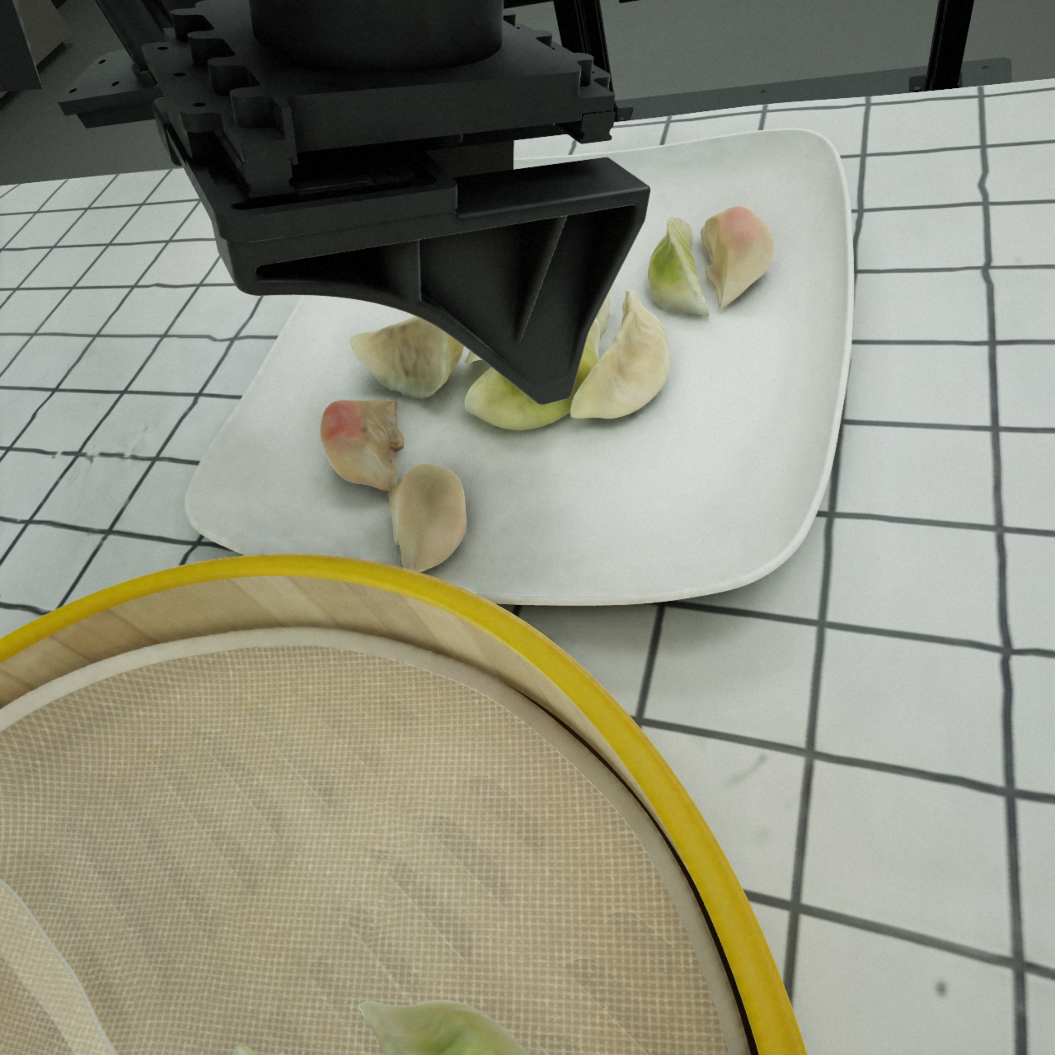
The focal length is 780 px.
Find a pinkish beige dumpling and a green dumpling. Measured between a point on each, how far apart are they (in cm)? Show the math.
Pinkish beige dumpling: pixel (742, 251), depth ≈ 29.2 cm
Green dumpling: pixel (677, 274), depth ≈ 29.8 cm
Offset across the image ≈ 2.4 cm
Depth offset = 29.8 − 29.2 = 0.6 cm
Distance = √(offset across the image² + depth offset²) = √(2.4² + 0.6²) = 2.5 cm
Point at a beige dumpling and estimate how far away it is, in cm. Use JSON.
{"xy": [426, 349], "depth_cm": 30.2}
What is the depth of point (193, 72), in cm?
17.0
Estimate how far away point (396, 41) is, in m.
0.159
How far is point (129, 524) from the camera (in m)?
0.327
